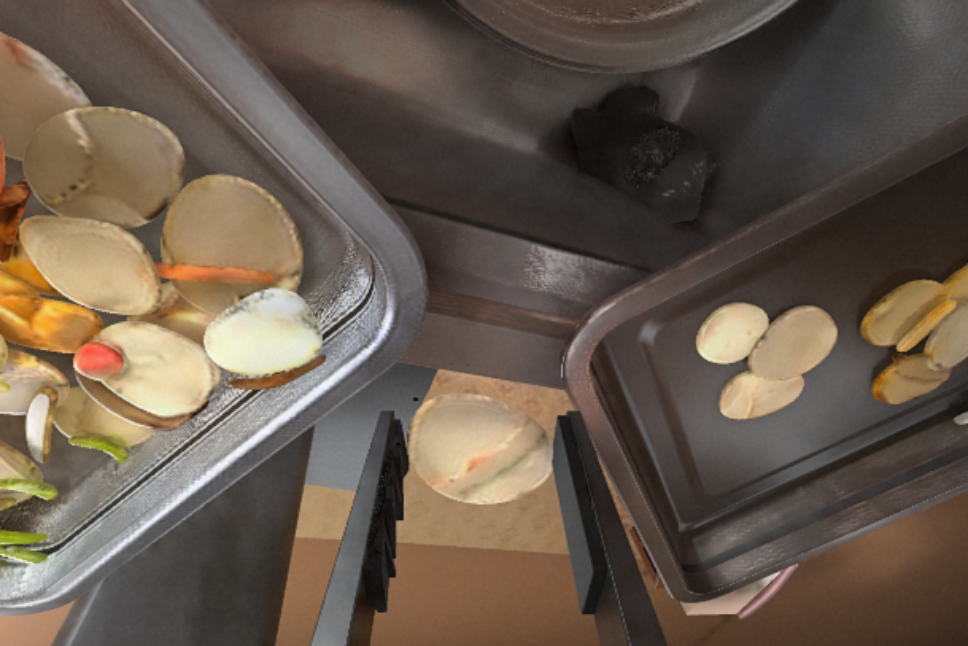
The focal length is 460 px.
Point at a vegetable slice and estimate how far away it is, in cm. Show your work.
Position in the image: (515, 459)
Edge pixels: (408, 448), (552, 448)
Apparent size = 552 - 408 = 144 px
Actual size ≈ 4.4 cm
Depth = focal length * actual size / apparent size = 460 * 4.4 / 144 = 14.1 cm
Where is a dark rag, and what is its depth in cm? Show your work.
Position in the image: (622, 123)
Edge pixels: (580, 109), (705, 182)
Apparent size = sqrt((705 - 580)^2 + (182 - 109)^2) = 145 px
Actual size ≈ 12.7 cm
Depth = focal length * actual size / apparent size = 460 * 12.7 / 145 = 40.3 cm
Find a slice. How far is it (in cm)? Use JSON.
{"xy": [886, 326], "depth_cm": 23.9}
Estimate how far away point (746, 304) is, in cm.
22.1
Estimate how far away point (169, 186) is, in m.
0.15
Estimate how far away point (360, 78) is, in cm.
37.4
